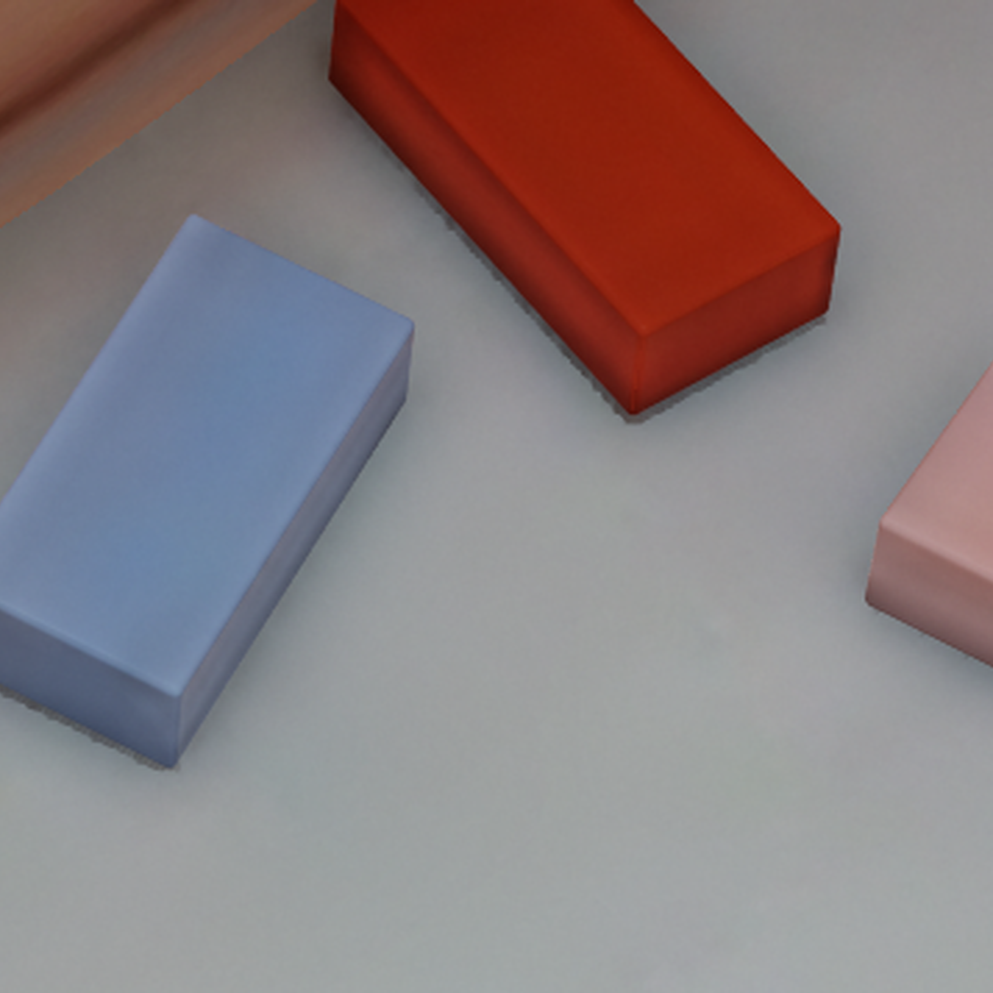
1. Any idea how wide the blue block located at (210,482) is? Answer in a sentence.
The real-world width of the blue block located at (210,482) is close to 3.1 cm.
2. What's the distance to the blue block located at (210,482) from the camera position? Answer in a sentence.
From the lens, the blue block located at (210,482) is about 115.3 cm away.
